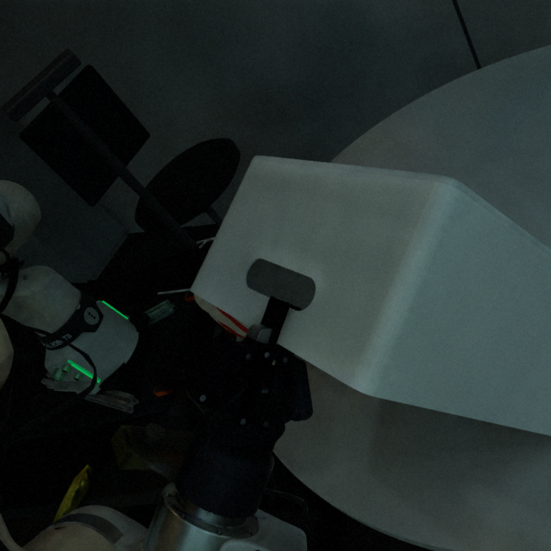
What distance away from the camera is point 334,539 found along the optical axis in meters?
1.345

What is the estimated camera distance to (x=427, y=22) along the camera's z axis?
1596 millimetres

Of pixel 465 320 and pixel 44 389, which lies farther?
pixel 44 389

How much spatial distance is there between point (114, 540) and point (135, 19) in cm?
206.0

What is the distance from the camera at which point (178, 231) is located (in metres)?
1.266

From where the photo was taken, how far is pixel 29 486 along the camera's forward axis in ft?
3.391

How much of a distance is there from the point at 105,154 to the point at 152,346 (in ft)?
1.367

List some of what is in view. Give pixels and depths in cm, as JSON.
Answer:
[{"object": "yellow block", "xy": [70, 503], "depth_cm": 90.3}, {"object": "white box", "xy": [427, 260], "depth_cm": 37.2}]

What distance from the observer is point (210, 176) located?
65.79 inches

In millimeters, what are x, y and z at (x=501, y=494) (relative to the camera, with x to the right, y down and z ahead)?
(254, 246, 601)

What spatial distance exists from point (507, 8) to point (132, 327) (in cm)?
131.2

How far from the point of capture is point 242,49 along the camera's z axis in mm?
1966

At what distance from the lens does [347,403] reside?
0.797 metres

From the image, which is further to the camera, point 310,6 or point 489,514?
point 310,6

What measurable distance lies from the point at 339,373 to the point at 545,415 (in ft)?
0.933

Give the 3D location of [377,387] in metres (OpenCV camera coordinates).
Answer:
(0.071, 0.078, 0.372)

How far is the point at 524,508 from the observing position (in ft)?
1.902

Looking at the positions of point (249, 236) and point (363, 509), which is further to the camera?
point (363, 509)
